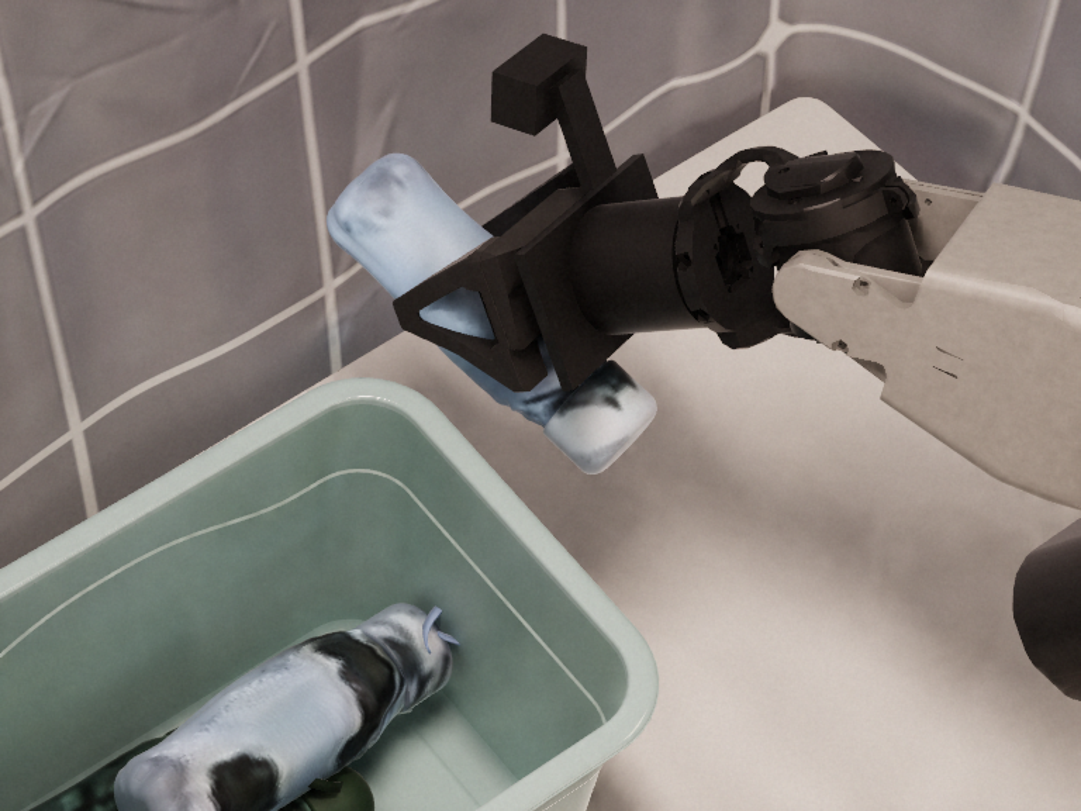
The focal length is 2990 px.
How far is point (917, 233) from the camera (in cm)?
125.7
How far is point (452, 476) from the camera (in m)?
1.319
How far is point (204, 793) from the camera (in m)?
1.312
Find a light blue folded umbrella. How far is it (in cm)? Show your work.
Location: (410, 220)
Edges: (363, 267), (441, 188)
Size in the image = √((441 − 363)² + (267 − 188)²) = 111 px
True size ≈ 5.0 cm
Distance from the camera = focal length × true size ÷ size in the image = 2990 × 5.0 ÷ 111 = 134.7 cm
